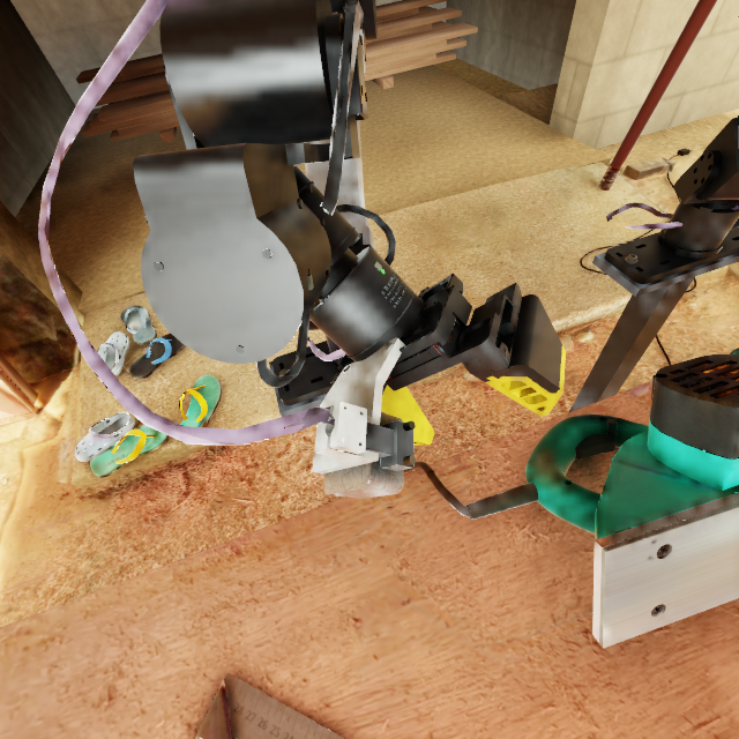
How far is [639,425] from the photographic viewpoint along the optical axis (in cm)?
32.0

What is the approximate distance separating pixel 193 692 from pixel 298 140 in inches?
14.68

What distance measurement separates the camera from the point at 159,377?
1.297m

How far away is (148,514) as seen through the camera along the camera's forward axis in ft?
3.676

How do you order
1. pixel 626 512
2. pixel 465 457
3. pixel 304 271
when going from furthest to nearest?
pixel 465 457 > pixel 626 512 > pixel 304 271

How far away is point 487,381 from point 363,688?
239 mm

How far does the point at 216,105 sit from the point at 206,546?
112.7cm

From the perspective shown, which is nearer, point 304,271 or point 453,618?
point 304,271

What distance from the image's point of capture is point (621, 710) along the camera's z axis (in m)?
0.244

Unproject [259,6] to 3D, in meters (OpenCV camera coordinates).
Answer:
(-0.044, -0.145, 0.151)

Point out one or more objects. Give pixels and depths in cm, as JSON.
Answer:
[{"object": "green electric planer", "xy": [642, 513], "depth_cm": 20.9}, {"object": "green flip flop", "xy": [112, 461], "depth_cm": 113.8}, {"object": "black flip flop", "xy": [154, 358], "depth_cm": 132.4}]

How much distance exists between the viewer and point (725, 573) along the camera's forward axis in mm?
217

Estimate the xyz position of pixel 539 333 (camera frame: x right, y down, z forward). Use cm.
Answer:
(9.1, -2.0, 20.3)

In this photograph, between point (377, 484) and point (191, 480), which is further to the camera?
point (191, 480)

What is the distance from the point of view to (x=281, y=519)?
3.462ft

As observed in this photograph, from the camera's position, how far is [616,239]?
57.62 inches

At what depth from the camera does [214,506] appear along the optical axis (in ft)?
3.624

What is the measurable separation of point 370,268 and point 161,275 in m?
0.107
